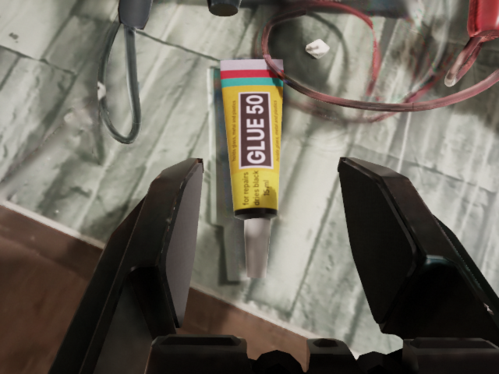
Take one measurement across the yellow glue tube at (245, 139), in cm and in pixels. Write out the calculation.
True size ≈ 2.5 cm
Edges: (226, 140), (280, 138)
Size in the image = √((280 - 226)² + (140 - 138)²) = 54 px
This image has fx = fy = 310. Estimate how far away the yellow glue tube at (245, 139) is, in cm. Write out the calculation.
Depth = focal length · true size / size in the image = 310 · 2.5 / 54 = 14.4 cm
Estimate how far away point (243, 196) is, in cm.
13.6
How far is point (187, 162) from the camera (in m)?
0.099
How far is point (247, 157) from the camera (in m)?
0.140
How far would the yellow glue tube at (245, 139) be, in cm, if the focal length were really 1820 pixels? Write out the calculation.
Depth = focal length · true size / size in the image = 1820 · 2.5 / 54 = 84.3 cm
